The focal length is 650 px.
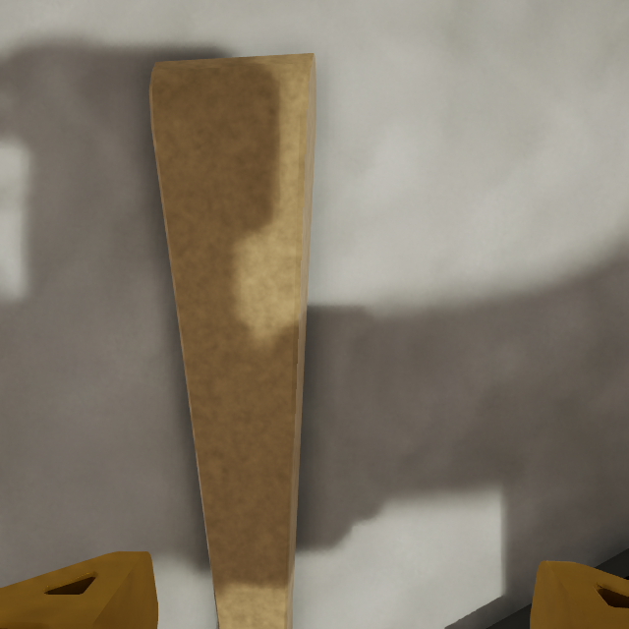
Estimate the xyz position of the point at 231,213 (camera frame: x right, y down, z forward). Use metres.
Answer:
(-0.020, -0.024, 0.158)

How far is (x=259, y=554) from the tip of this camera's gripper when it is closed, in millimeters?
87

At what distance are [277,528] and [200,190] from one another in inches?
3.50

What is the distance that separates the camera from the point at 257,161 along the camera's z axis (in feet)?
0.508

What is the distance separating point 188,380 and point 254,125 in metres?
0.066

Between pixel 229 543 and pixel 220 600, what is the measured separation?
0.055 feet

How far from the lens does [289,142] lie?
15.3cm

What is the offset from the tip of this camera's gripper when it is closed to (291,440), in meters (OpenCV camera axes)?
(-0.010, -0.005, 0.075)

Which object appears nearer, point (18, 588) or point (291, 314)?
point (18, 588)

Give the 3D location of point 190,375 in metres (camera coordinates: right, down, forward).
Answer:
(-0.032, 0.016, 0.166)

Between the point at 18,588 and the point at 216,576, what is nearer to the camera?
the point at 18,588

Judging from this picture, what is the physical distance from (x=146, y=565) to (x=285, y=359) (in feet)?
0.261

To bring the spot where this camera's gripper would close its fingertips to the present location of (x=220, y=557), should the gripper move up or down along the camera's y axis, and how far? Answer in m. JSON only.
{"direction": "down", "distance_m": 0.028}

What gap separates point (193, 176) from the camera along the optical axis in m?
0.157

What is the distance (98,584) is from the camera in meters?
0.077

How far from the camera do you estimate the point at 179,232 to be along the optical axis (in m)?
0.160

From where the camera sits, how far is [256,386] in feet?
0.539

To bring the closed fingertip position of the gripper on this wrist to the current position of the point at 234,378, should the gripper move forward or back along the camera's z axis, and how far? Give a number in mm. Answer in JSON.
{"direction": "forward", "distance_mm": 74}

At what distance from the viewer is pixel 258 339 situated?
0.533ft

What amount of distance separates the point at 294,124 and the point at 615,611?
0.388ft

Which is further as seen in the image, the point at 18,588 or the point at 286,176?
the point at 286,176

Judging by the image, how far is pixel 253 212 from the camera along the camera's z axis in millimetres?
157

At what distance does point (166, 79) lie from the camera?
0.158 metres

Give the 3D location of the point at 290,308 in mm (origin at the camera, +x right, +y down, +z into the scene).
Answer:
(-6, -2, 160)
